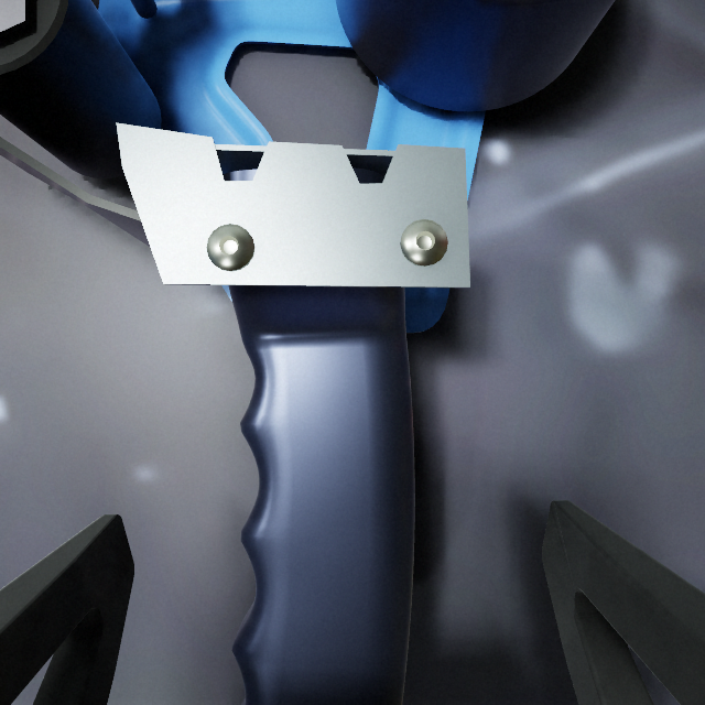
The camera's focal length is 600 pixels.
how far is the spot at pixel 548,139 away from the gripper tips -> Distance from the claw tips to the spot at pixel 548,139 is estimated at 5.2 in.
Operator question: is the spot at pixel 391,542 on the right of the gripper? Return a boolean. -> True
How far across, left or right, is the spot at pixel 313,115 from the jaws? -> Relative to the jaws, the side-to-side position of the spot at pixel 313,115 is 0.2 in to the left.
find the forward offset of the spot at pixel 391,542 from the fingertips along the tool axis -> In the gripper's forward direction, the gap from the tips to the spot at pixel 391,542 measures 0.4 in.
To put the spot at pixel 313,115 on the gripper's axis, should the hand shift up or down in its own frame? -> In the end effector's frame, pointing straight at the spot at pixel 313,115 requires the gripper to move up.
